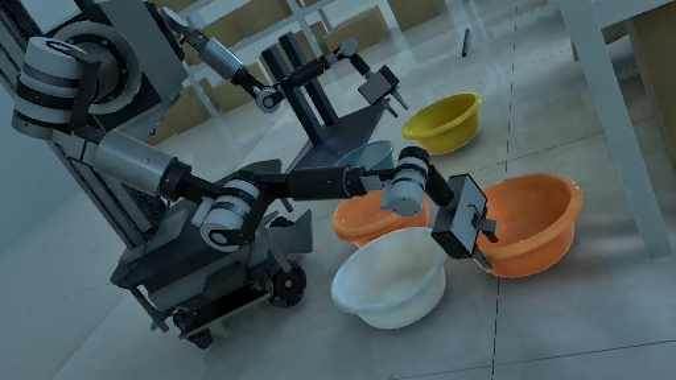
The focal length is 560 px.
Input: What distance is the surface at <118, 38> from the camera at?
A. 0.6 m
B. 1.2 m
Output: B.
Input: How far is the yellow basin located at <444, 120> from me, looking through this camera?
A. 2.1 m
B. 1.0 m
C. 0.5 m
D. 0.2 m
Output: A.
Input: Is the surface at <398, 133> nearer the camera than the surface at <411, 271>, or is it the reverse?
A. the surface at <398, 133>
B. the surface at <411, 271>
Output: B.
Input: Estimate how far from the lens the white basin located at <412, 259> is.
A. 1.0 m
B. 1.4 m
Output: B.
Input: Which is further into the scene, the surface at <102, 348> or the surface at <659, 199>?
A. the surface at <659, 199>
B. the surface at <102, 348>
Output: B.
Input: Please tell me the depth of the surface at <376, 242> as seen from the camera.
A. 2.3 m
B. 3.6 m
C. 1.4 m
Output: C.
Input: How far into the scene is the surface at <330, 305>, counting from the camera?
A. 2.7 m
B. 1.5 m
C. 4.7 m
D. 0.8 m
Output: B.
